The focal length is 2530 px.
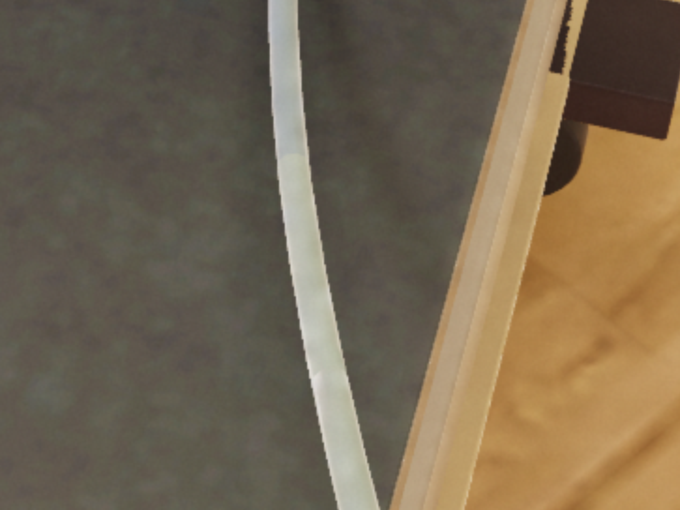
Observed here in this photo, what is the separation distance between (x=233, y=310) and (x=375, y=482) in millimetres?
30

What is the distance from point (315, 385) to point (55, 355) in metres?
0.063

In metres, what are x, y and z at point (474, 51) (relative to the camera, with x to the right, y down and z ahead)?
(0.018, -0.027, 0.334)

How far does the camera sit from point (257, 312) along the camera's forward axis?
30.5cm

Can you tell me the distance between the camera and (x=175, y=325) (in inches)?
11.93

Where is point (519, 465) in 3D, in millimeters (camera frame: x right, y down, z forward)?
(82, 96, 1156)

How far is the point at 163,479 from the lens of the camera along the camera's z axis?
28.9cm

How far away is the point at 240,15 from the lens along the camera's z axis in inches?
13.22

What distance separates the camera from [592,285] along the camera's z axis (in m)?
1.224

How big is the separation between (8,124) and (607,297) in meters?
0.915

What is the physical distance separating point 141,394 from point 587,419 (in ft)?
2.922

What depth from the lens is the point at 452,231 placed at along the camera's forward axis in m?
0.314

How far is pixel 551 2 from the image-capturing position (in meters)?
1.052

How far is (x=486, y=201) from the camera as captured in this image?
3.220ft

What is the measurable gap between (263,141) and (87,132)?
0.073 ft

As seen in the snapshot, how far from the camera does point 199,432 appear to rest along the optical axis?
0.294 m

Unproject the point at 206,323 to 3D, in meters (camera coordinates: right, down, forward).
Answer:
(-0.016, 0.008, 0.303)

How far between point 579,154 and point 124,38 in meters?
0.896
